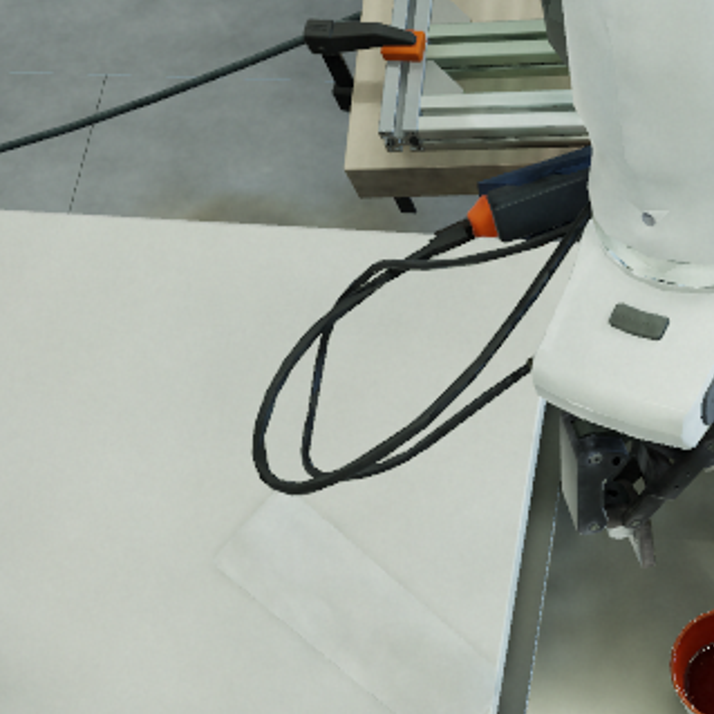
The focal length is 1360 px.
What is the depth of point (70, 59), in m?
2.35
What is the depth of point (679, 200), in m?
0.44
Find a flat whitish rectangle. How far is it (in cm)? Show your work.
Pixel: (325, 609)
Edges: (329, 660), (396, 580)
Span in pixels = √((396 − 329)² + (660 − 580)²) = 104 px
Real span ≈ 7.7 cm
Distance = focal length × real span / span in pixels = 1360 × 7.7 / 104 = 100.7 cm
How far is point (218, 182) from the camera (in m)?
2.20
